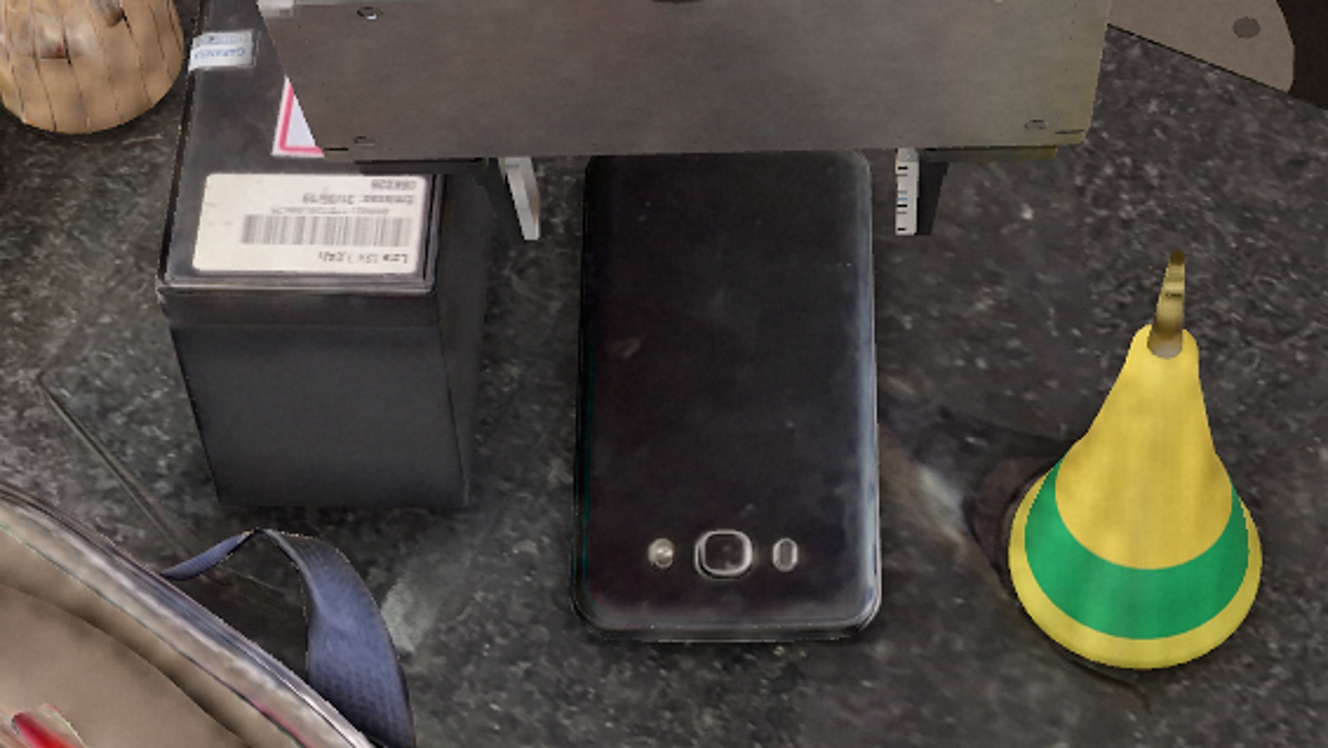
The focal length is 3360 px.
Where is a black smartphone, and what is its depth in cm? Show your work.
Pixel: (720, 276)
Edges: (575, 395), (876, 395)
Apparent size = 876 - 575 = 301 px
Physical size ≈ 7.6 cm
Distance from the camera = focal length × physical size / apparent size = 3360 × 7.6 / 301 = 84.8 cm
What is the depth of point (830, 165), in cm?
89.0
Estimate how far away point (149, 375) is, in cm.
87.5
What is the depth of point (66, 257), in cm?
89.9
